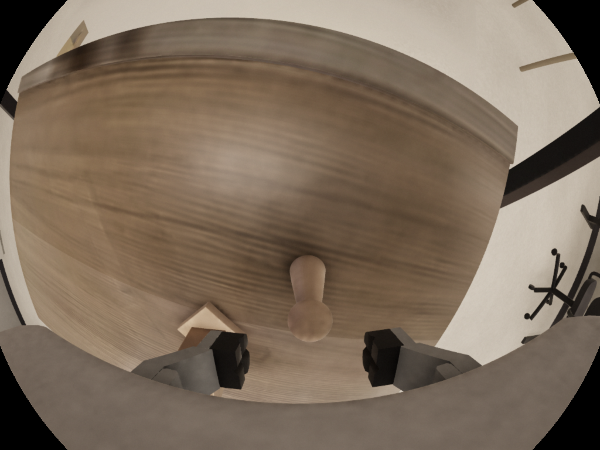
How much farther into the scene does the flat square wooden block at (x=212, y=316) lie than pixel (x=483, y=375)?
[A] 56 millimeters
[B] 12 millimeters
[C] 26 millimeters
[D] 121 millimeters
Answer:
D
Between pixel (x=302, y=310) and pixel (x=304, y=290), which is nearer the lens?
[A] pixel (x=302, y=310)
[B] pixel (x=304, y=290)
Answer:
A
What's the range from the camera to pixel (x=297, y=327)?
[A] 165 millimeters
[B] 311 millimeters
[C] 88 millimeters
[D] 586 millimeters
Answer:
C
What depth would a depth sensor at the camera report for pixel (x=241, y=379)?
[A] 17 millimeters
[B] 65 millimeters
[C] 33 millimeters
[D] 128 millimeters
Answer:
B
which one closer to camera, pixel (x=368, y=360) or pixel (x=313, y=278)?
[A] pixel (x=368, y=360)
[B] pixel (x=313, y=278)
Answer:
A
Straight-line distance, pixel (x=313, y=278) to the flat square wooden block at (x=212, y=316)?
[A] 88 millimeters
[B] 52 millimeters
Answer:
A
